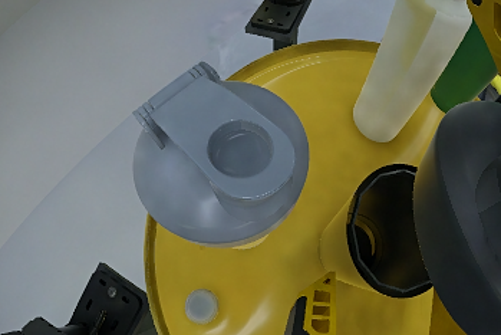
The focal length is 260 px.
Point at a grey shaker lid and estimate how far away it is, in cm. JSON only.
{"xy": [237, 163], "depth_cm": 9.8}
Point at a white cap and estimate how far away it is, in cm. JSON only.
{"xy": [197, 304], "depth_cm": 24.4}
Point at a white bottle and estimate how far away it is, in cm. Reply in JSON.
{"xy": [429, 20], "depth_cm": 13.0}
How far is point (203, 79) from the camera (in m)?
0.12
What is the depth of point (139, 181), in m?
0.13
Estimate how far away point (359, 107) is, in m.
0.28
